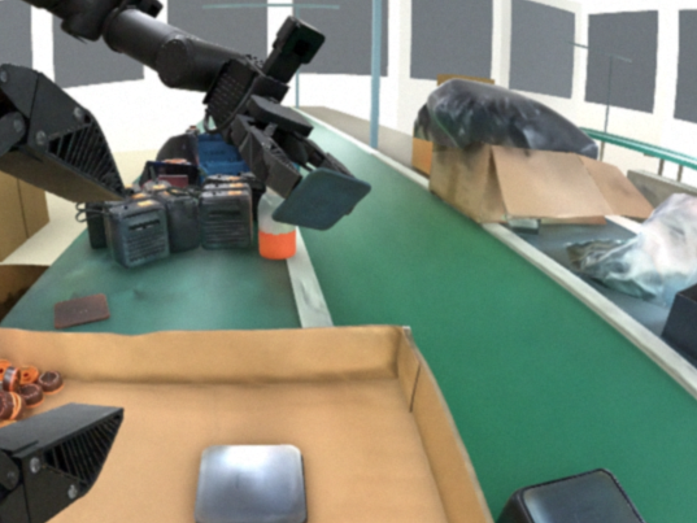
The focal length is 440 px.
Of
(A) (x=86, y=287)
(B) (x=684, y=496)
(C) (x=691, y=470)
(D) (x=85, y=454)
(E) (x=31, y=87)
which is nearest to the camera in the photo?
(E) (x=31, y=87)

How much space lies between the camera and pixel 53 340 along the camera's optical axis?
1.153ft

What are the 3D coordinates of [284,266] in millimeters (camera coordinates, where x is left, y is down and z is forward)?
(96, 8, 662)

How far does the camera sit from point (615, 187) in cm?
92.0

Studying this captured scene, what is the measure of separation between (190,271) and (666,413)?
2.133 feet

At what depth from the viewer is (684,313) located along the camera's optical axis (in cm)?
46.9

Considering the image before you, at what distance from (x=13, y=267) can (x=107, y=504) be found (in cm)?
108.5

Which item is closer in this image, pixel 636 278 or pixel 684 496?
pixel 684 496

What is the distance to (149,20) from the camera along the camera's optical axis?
556mm

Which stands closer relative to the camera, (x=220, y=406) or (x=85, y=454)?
(x=85, y=454)

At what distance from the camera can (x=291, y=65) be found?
0.47m

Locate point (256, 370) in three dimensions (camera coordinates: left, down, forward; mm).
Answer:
(84, 101, 394)

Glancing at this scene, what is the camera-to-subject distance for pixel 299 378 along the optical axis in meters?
0.40

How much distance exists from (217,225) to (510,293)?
46.9 cm

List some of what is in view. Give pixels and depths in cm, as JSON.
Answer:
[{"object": "cardboard box", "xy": [519, 183], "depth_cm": 85.2}, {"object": "knob", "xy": [22, 379], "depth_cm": 33.7}]

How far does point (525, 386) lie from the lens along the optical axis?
431 millimetres

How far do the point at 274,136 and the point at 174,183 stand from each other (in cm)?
62.8

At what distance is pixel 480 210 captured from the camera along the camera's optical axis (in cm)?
90.9
